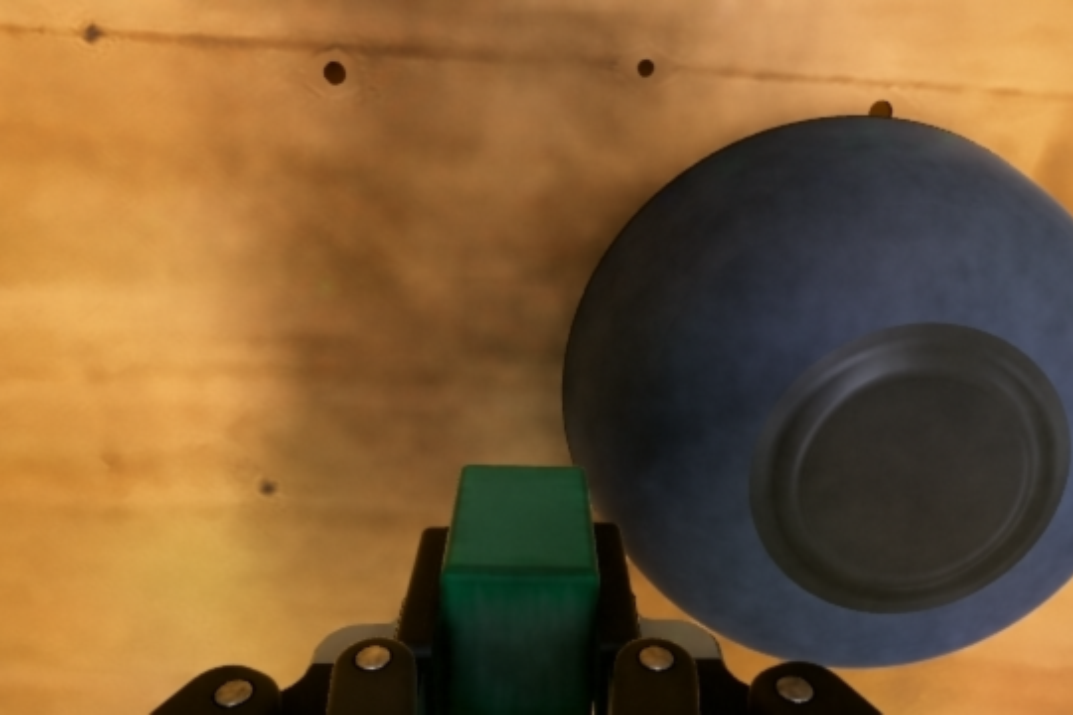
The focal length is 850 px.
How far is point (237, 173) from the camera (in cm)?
25.3
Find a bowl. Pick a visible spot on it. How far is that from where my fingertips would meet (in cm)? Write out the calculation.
Where the fingertips would meet: at (521, 564), depth: about 16.8 cm
Bowl: at (871, 316), depth: about 20.0 cm
Ahead = object depth - fingertip depth = 20.0 - 16.8 = 3.2 cm
Right of the fingertips: about 8.2 cm
Down from the fingertips: about -5.1 cm
Distance = sqrt(ahead^2 + right^2 + down^2) = sqrt(3.2^2 + 8.2^2 + (-5.1)^2) = 10.2 cm
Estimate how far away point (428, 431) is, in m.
0.28
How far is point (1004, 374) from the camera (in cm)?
20.1
